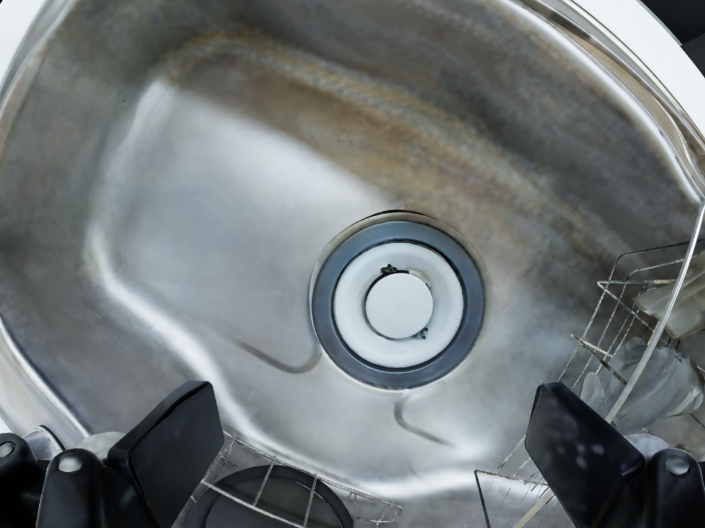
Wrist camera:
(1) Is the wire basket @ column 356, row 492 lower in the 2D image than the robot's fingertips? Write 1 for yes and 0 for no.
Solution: 1.
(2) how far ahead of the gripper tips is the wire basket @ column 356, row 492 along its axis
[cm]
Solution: 15.4 cm in the pointing direction.
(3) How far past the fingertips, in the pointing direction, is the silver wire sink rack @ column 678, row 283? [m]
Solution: About 0.047 m, forward only.
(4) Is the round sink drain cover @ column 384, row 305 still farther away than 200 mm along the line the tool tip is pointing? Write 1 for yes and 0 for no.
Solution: 1
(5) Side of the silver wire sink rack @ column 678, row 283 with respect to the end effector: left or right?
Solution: The silver wire sink rack @ column 678, row 283? right.
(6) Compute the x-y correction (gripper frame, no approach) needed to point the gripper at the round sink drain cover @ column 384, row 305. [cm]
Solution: Go 1.2 cm to the right and 3.6 cm down.
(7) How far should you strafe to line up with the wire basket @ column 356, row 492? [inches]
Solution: 0.7 in to the left.
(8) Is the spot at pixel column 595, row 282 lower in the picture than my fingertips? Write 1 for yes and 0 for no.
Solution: 0.
